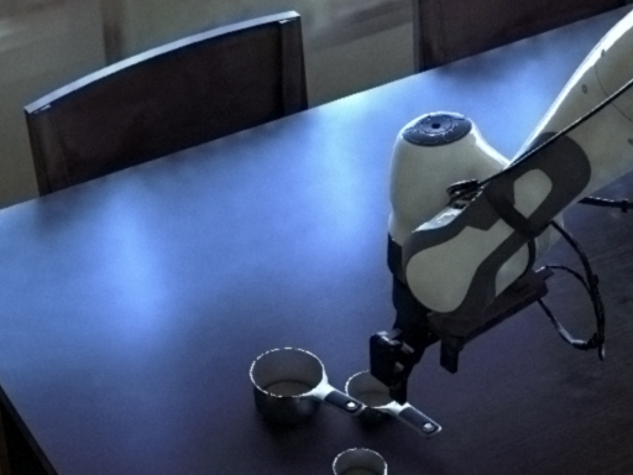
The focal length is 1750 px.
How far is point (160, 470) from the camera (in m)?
1.99
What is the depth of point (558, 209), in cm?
154.3
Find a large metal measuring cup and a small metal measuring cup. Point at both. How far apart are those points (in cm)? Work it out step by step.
Large metal measuring cup: pixel (291, 397), depth ≈ 201.1 cm
Small metal measuring cup: pixel (360, 470), depth ≈ 197.3 cm
Gap in the image plane ≈ 10.9 cm
Depth gap = 201.1 - 197.3 = 3.8 cm
Distance = √(gap in the image plane² + depth gap²) = √(10.9² + 3.8²) = 11.5 cm
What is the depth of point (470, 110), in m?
2.55
